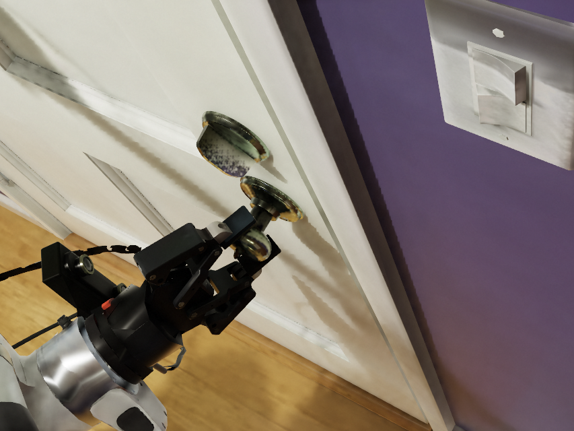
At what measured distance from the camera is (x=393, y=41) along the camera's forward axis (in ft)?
1.46

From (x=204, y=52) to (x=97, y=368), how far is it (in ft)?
0.99

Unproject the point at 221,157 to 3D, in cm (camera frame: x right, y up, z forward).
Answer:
(-5.2, 4.6, 65.8)

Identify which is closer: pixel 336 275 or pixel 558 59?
pixel 558 59

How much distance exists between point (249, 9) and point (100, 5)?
21.6cm

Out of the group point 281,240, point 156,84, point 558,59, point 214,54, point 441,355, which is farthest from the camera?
point 441,355

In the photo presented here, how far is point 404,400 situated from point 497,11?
1.12 m

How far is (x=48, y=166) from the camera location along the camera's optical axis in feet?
4.58

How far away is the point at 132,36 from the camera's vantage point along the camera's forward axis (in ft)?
1.97

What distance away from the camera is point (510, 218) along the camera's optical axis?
0.57 metres

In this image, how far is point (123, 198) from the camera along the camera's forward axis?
3.863ft

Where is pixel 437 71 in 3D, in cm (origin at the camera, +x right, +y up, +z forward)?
(8.1, 7.7, 44.5)

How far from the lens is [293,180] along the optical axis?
69.0 cm

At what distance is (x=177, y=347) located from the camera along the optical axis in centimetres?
74.7

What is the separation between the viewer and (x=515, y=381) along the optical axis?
95.6 centimetres

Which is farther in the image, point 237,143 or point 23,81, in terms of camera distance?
point 23,81

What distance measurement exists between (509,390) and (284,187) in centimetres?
46.5

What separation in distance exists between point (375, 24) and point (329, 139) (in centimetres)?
13.7

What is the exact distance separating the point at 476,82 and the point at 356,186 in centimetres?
22.4

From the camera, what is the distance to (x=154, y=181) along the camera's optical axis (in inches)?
38.39

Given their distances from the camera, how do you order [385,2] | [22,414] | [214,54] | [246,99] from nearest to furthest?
[385,2], [214,54], [246,99], [22,414]

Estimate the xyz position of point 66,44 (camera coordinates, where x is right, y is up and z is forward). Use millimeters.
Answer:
(-201, 156, 756)

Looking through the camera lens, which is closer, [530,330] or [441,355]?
[530,330]
